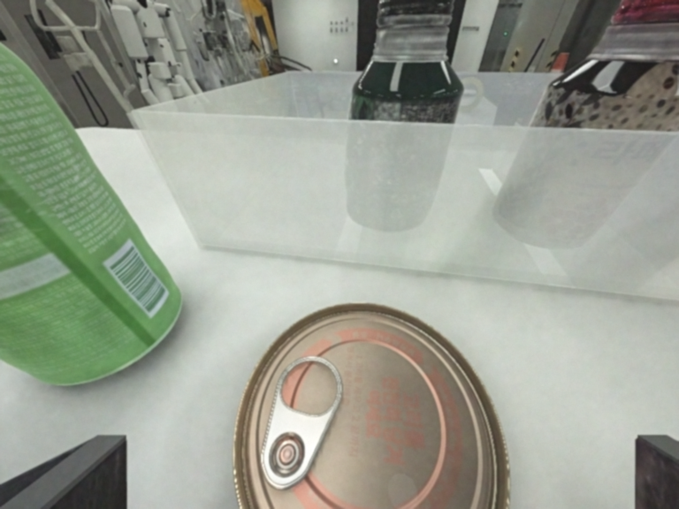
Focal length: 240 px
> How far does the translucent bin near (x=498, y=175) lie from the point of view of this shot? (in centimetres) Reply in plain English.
The z-distance from the camera to the translucent bin near (x=498, y=175) is 10.8 centimetres.
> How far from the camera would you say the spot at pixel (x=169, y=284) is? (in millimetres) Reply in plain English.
In this image, the depth of the spot at pixel (x=169, y=284) is roughly 123 millimetres.
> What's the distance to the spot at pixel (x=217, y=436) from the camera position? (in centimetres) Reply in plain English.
The distance from the camera to the spot at pixel (x=217, y=436) is 9.3 centimetres.
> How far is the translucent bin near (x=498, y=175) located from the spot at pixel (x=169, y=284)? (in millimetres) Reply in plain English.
Straight-line distance, the translucent bin near (x=498, y=175) to the spot at pixel (x=169, y=284): 165 millimetres.
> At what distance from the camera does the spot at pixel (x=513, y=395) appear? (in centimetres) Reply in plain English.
From the lens, the spot at pixel (x=513, y=395) is about 10.3 centimetres away.
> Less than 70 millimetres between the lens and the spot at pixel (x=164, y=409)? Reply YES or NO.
NO
